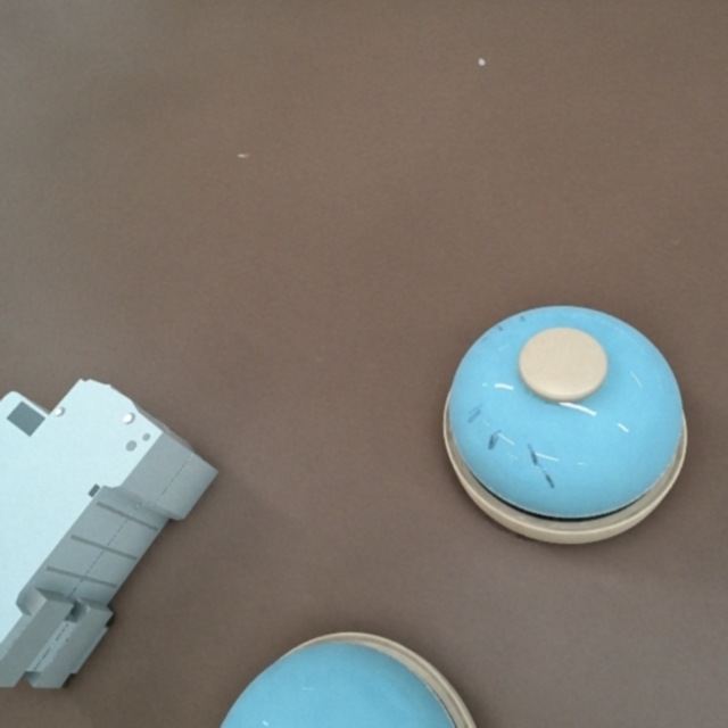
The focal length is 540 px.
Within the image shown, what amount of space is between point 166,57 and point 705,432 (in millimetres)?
385

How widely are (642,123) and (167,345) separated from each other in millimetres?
216

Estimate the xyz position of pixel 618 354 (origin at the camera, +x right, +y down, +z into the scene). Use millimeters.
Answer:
(61, -2, 130)

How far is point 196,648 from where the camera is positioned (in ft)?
0.526

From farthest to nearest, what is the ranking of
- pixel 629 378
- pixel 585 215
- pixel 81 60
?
pixel 81 60 > pixel 585 215 > pixel 629 378

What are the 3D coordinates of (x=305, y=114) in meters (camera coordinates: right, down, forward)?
(-0.031, -0.133, 0.288)

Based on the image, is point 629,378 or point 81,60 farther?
point 81,60

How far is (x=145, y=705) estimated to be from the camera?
0.512 ft

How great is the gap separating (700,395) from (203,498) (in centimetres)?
16.1

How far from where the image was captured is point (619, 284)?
0.186m

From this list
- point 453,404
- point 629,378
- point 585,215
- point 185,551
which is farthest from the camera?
point 585,215

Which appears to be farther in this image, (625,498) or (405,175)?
(405,175)

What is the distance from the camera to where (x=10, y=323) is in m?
0.262

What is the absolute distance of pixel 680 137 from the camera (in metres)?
0.213

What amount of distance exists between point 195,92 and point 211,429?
23.5cm

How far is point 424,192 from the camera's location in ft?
0.767

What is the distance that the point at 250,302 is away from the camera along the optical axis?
228 millimetres

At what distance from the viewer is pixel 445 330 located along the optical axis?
0.195 meters

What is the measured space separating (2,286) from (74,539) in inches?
7.33

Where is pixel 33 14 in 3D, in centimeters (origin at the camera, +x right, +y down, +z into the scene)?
(-28.9, -30.6, 47.3)

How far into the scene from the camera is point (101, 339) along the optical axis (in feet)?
0.786

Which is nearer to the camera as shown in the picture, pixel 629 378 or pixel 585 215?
pixel 629 378

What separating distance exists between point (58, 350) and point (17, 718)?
14.2 cm
